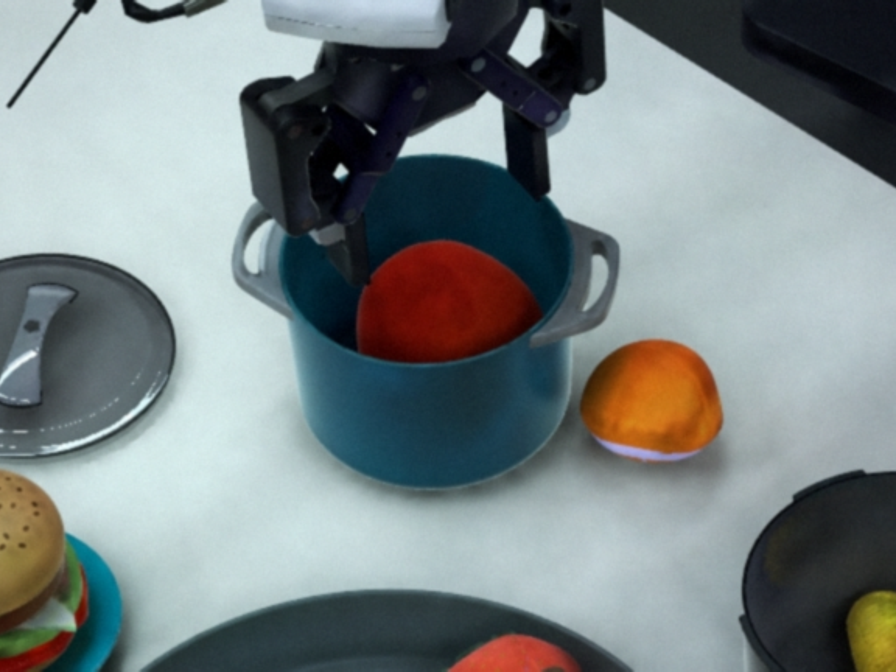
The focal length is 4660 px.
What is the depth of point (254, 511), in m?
1.807
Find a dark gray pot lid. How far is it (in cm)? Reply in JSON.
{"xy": [55, 371], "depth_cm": 184.6}
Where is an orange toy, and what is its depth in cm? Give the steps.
Location: (674, 386)
Opposite edges: (580, 400), (720, 400)
Span in the image = 720 - 580 = 140 px
Physical span ≈ 5.4 cm
Distance from the camera = focal length * physical span / span in the image = 4660 * 5.4 / 140 = 179.7 cm
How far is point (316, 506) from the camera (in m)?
1.808
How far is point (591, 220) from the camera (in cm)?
190.8
